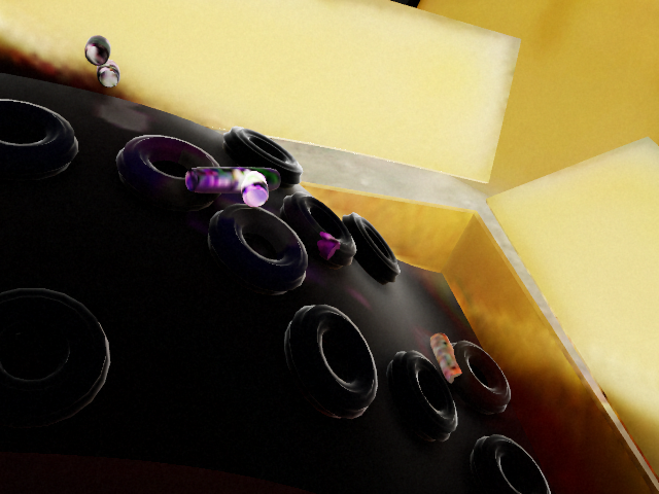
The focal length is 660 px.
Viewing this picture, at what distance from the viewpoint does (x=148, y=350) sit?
0.825 feet

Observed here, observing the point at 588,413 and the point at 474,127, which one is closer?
the point at 588,413

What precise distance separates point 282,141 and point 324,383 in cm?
84.4

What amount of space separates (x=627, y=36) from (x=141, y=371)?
3.299 ft

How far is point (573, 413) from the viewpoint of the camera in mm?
410

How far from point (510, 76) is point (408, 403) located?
29.6cm

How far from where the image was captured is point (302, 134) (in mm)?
462

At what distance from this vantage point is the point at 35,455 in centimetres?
21.4

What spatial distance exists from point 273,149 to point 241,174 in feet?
0.322

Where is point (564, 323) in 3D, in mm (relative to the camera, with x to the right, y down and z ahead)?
(150, 49, 423)

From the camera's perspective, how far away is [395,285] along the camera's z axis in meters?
0.460

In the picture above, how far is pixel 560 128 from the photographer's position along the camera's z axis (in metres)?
1.098

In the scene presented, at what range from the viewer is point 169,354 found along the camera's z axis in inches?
10.04

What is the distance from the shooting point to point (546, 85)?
1084 millimetres

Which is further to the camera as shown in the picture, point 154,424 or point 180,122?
point 180,122

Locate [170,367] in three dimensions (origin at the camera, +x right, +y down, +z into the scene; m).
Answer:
(-0.060, 0.046, 0.252)

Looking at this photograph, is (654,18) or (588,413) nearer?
(588,413)
